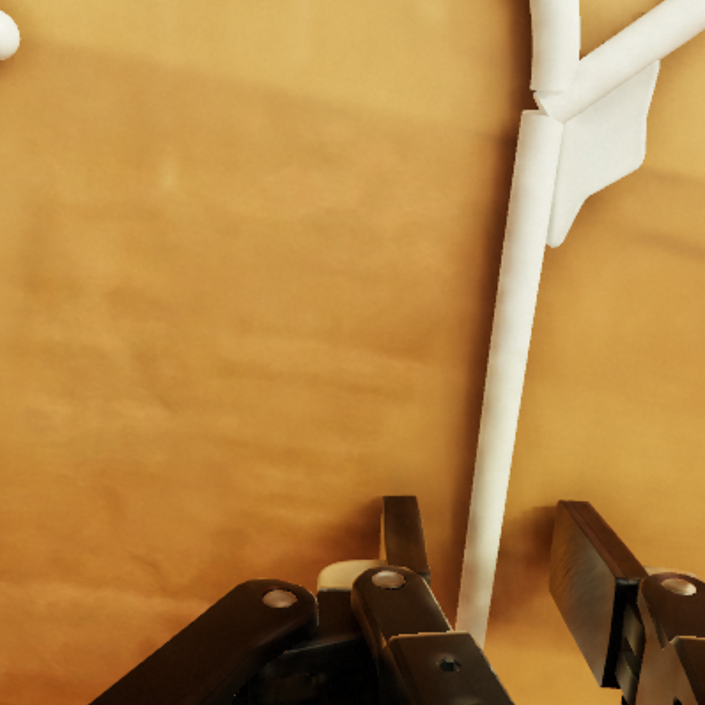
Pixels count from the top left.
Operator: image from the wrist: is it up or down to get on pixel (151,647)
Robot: Down.
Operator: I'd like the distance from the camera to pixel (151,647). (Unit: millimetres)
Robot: 188 millimetres.
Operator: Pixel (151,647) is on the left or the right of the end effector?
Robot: Left.
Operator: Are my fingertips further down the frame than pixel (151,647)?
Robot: No.
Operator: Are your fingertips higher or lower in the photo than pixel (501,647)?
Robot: Higher.
